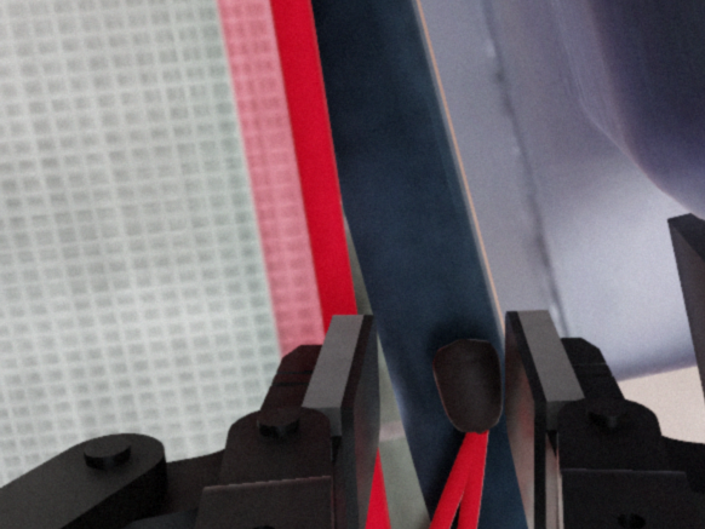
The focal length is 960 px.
How far does the TCP still need to travel forward to reach the level of the spot at (207,449)? Reply in plain English. -> The fingertips would draw even with the spot at (207,449) after a forward move of 1.5 cm.
Does the robot need to move its hand up or down, as its camera sees things, to point at the spot at (207,449)? Reply in plain English. -> As shown by the wrist cam, the gripper reaches the spot at (207,449) in aim by moving down.
How should I move, left or right, to get my gripper in line with the spot at (207,449)? Reply in plain English. -> To reach the spot at (207,449), the hand has to go left.
